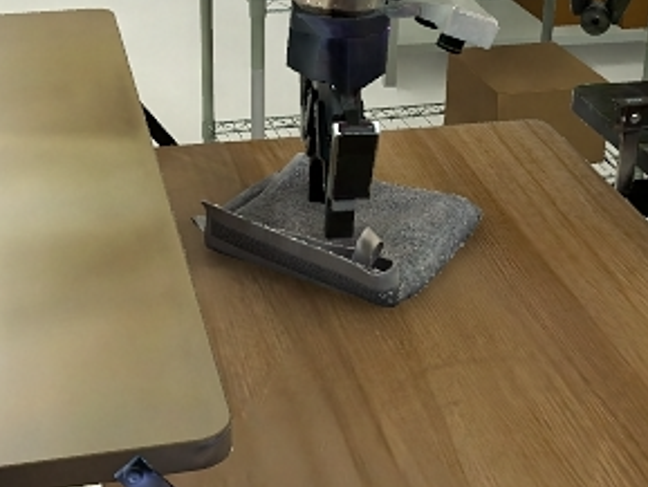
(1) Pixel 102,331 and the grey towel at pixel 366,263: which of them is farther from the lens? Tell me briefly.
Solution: Farther: the grey towel at pixel 366,263
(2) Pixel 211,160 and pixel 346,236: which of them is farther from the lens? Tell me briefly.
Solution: Farther: pixel 211,160
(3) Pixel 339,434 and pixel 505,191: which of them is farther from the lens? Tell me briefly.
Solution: Farther: pixel 505,191
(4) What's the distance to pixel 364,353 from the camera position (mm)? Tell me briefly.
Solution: It's about 880 mm away.
